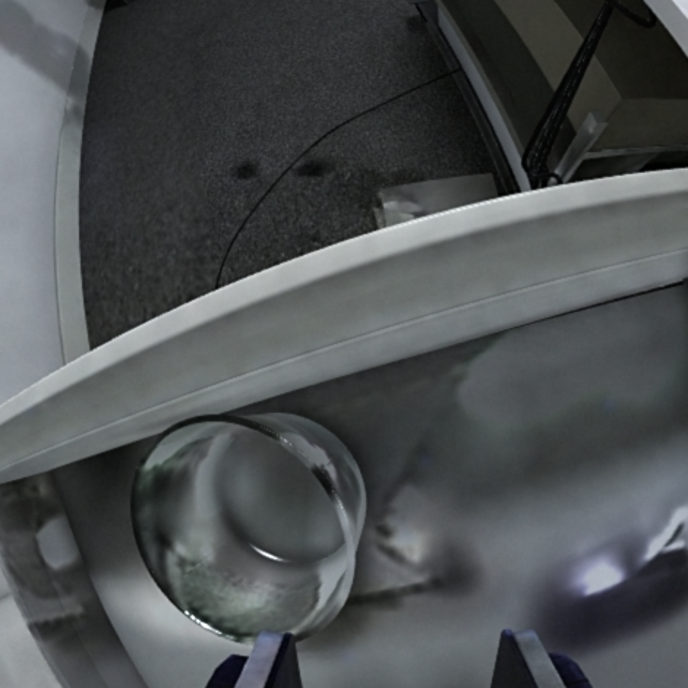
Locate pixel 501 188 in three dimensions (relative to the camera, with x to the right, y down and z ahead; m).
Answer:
(0.373, -0.391, 0.882)

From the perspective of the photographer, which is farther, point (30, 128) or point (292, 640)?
point (30, 128)

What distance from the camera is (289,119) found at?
1.018m

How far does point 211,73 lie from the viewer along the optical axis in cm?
110.3

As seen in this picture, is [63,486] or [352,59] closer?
[63,486]

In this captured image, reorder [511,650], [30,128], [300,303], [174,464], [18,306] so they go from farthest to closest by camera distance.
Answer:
[30,128] > [18,306] > [174,464] > [300,303] > [511,650]

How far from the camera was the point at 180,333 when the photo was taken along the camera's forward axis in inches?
3.37

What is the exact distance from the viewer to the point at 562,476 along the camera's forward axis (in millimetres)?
189

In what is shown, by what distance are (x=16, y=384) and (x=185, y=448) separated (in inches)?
39.40

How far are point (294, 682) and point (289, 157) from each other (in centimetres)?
111.5

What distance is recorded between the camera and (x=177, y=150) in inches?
43.08

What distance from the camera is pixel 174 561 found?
16.9cm

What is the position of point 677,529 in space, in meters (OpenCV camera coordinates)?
(0.206, 0.111, 0.168)

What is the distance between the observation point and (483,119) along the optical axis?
813mm

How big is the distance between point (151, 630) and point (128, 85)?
1.714 m

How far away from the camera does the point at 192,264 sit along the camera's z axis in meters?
1.041

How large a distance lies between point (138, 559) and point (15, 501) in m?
0.117

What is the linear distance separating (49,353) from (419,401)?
1.162 meters

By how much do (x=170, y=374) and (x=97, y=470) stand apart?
0.756 ft

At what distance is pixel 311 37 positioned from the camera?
103.7 centimetres

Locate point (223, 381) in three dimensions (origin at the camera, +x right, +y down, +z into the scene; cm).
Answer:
(-3.0, 0.9, 9.6)

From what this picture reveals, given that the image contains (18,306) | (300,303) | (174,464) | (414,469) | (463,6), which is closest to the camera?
(300,303)

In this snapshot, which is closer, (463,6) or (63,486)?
(63,486)
